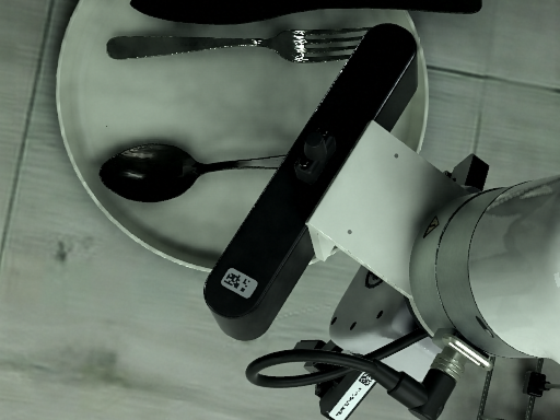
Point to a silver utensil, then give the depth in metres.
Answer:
(288,42), 0.831 metres

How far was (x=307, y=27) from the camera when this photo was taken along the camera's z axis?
33.04 inches

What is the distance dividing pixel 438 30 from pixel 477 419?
27.3cm

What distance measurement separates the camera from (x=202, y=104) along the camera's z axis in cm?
82.5

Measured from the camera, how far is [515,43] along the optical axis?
856mm

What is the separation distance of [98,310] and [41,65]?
0.566 feet

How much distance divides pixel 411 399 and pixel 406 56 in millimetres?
171

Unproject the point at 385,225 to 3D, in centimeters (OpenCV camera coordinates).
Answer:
(5.0, 0.7, 56.8)

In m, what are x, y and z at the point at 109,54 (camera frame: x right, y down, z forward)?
(-0.116, -0.107, 0.821)

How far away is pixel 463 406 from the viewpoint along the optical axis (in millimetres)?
821

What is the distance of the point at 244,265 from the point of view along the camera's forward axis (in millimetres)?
561

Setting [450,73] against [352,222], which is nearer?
[352,222]

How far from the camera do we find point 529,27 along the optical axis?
859 mm

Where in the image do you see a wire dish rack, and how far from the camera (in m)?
(531, 383), 0.809 m

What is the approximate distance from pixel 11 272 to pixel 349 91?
12.49 inches

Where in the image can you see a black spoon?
(130, 175)

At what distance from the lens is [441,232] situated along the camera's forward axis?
0.546 metres

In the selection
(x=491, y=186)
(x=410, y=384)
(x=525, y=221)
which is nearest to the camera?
(x=525, y=221)

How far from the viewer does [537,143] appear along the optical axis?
0.849 m

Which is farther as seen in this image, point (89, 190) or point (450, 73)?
point (450, 73)
